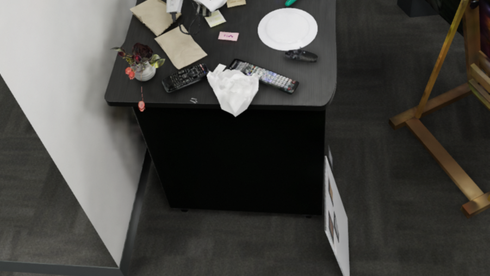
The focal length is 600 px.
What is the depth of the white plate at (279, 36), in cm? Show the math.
Real span ≈ 18.8 cm
Edge pixels: (257, 29), (317, 29)
Apparent span = 317 - 257 = 60 px
Depth = focal length * real span / apparent span = 600 * 18.8 / 60 = 188.0 cm
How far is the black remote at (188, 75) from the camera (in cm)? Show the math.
Real span ≈ 14.4 cm
Edge pixels: (163, 86), (208, 68)
Apparent span = sqrt((208 - 163)^2 + (86 - 68)^2) = 48 px
Depth = focal length * real span / apparent span = 600 * 14.4 / 48 = 180.0 cm
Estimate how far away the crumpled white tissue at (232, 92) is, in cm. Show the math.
Real span ≈ 12.2 cm
Edge pixels: (214, 92), (256, 92)
Apparent span = 256 - 214 = 42 px
Depth = focal length * real span / apparent span = 600 * 12.2 / 42 = 174.3 cm
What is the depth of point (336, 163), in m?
2.55
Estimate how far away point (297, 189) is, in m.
2.17
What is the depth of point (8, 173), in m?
2.75
